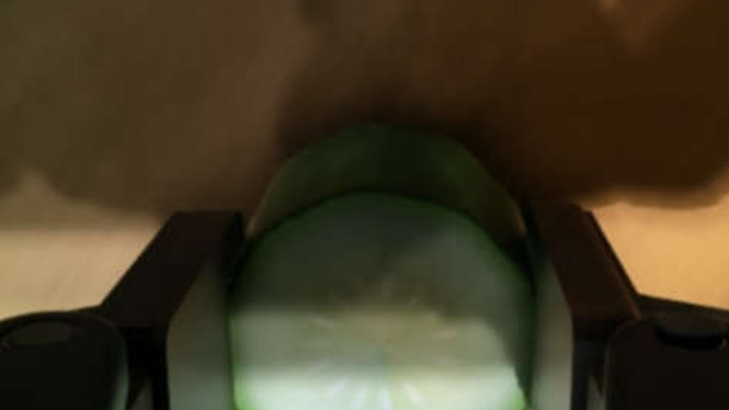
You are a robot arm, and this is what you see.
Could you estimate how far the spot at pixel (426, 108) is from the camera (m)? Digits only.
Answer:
0.131
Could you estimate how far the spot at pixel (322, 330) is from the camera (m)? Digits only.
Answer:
0.113
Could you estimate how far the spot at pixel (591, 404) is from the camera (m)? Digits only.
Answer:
0.083
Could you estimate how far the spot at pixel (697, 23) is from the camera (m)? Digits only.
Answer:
0.125
